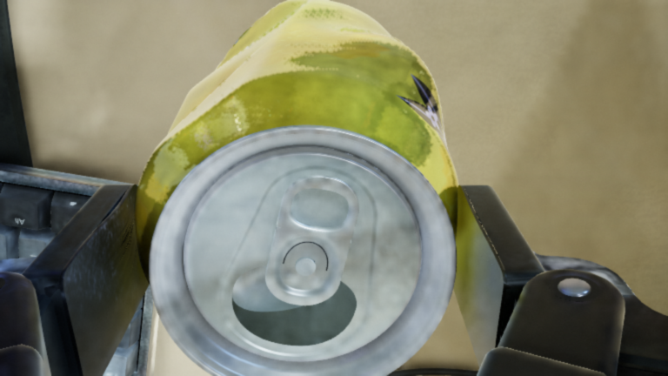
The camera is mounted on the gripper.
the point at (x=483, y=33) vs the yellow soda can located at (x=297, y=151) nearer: The yellow soda can located at (x=297, y=151)
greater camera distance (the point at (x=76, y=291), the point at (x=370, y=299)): The point at (x=370, y=299)
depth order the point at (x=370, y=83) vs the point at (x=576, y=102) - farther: The point at (x=576, y=102)
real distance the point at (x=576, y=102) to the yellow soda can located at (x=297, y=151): 240 millimetres
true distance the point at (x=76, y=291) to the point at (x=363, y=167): 49 millimetres
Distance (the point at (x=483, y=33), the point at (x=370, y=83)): 196 millimetres
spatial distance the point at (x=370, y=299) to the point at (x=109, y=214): 49 millimetres
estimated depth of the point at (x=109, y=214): 107 millimetres
